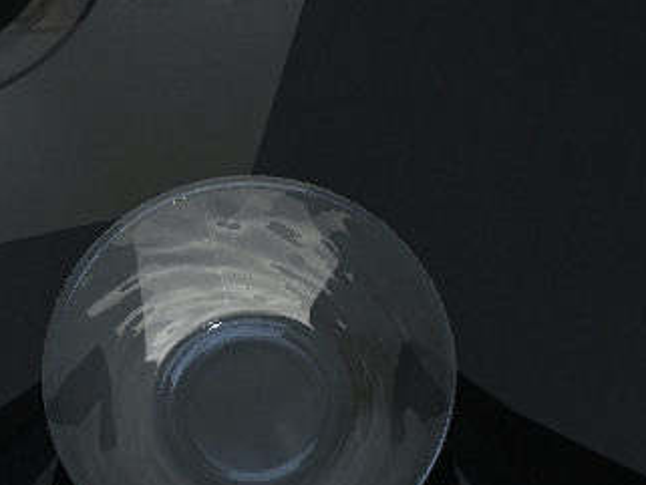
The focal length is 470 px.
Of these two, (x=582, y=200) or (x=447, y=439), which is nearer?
(x=447, y=439)

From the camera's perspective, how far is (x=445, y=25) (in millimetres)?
127

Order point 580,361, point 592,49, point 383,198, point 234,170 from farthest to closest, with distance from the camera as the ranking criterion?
point 234,170 > point 383,198 > point 580,361 > point 592,49

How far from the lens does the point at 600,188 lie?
106mm

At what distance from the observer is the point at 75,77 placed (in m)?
0.146

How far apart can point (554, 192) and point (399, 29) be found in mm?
70

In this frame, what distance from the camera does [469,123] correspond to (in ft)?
0.436

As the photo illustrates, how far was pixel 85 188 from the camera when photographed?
0.633 feet

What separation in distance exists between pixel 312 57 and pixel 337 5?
2.6 centimetres

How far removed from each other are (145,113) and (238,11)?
0.056 m

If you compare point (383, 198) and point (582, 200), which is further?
point (383, 198)

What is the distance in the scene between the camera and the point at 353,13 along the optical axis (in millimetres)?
153

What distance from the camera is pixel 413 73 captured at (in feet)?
0.469

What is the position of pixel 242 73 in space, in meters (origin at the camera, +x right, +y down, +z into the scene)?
(-0.032, -0.070, 0.186)

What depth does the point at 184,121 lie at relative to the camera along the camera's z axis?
192 mm

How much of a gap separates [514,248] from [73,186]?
0.581ft

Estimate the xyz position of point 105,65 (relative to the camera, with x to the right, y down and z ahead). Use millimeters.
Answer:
(-76, -64, 149)

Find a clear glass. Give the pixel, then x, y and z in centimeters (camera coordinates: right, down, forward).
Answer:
(246,369), at (-2.4, 4.1, 14.6)
